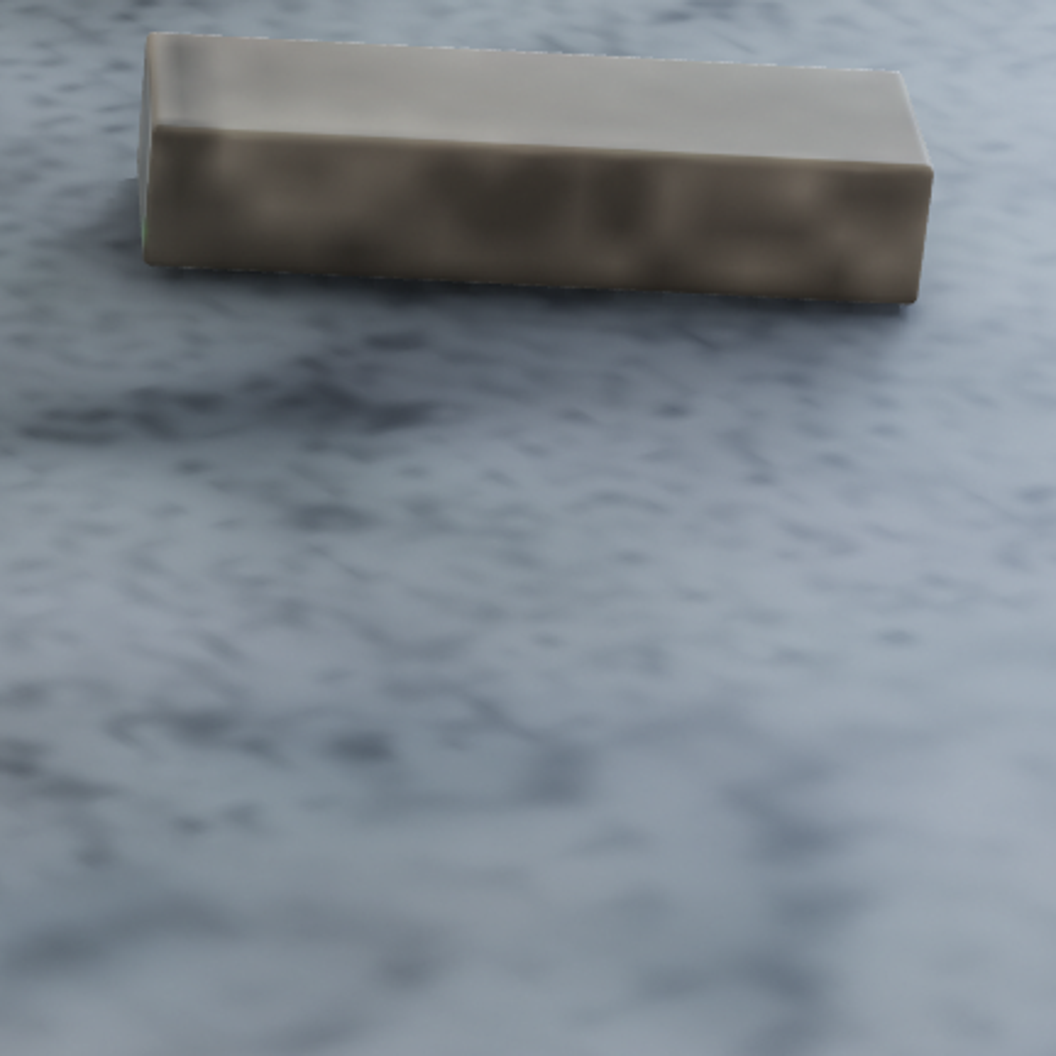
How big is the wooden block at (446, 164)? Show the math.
True size ≈ 7.6 cm
Opposite edges: (137, 148), (930, 189)
Apparent size = √((930 - 137)² + (189 - 148)²) = 794 px
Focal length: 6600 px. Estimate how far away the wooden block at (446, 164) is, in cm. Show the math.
Distance from the camera = focal length · true size / apparent size = 6600 · 7.6 / 794 = 63.2 cm
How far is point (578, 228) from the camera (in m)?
0.64
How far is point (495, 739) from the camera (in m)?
0.56
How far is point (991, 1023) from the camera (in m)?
0.52
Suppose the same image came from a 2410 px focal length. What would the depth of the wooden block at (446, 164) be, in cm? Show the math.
Distance from the camera = focal length · true size / apparent size = 2410 · 7.6 / 794 = 23.1 cm
